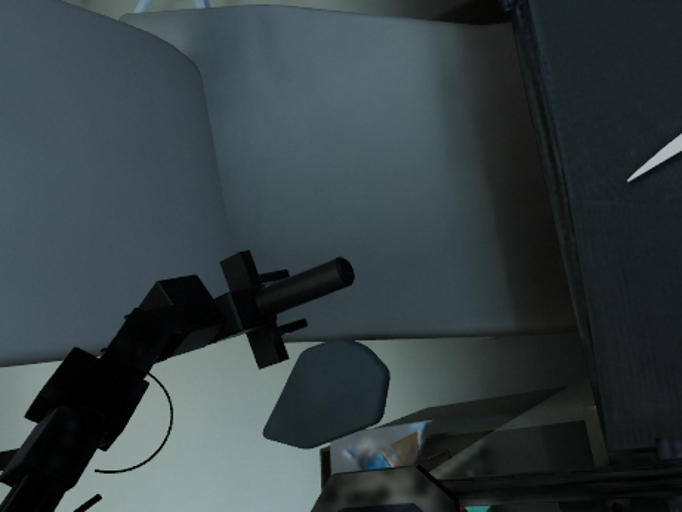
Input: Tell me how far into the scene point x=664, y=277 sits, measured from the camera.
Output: about 0.384 m
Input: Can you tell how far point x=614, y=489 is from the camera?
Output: about 0.384 m
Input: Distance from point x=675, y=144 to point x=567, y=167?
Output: about 0.081 m
